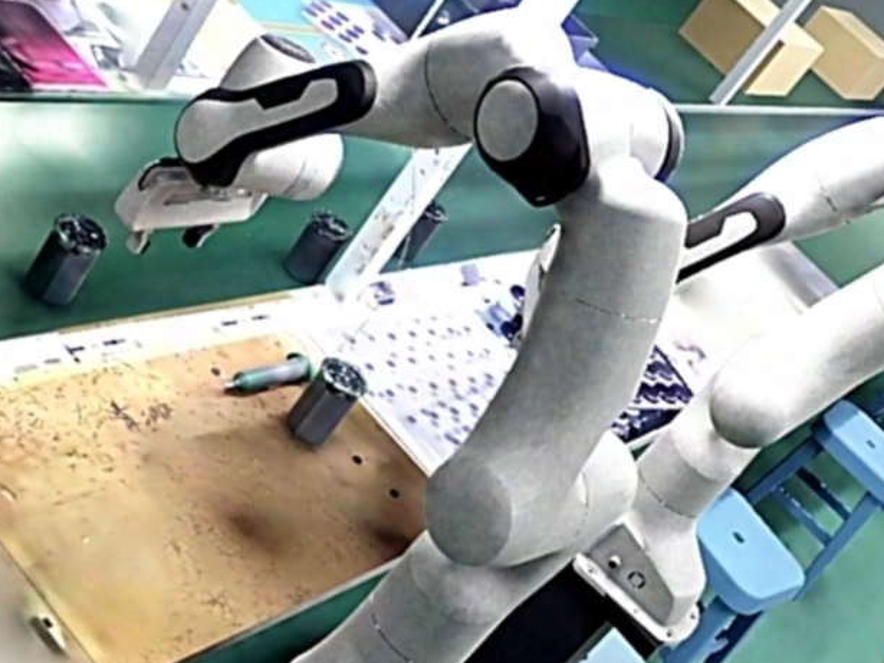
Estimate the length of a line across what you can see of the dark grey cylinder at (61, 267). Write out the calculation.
True span ≈ 11.3 cm
Endpoints: (43, 303), (88, 218)
Span in pixels = √((88 - 43)² + (303 - 218)²) = 96 px
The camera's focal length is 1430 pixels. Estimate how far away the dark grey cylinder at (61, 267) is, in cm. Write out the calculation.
Distance = focal length × true span / span in pixels = 1430 × 11.3 / 96 = 168.3 cm
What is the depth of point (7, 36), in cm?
205.5
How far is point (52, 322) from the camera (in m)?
1.677
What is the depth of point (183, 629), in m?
1.409
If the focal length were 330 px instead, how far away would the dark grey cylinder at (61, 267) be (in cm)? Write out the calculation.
Distance = focal length × true span / span in pixels = 330 × 11.3 / 96 = 38.8 cm
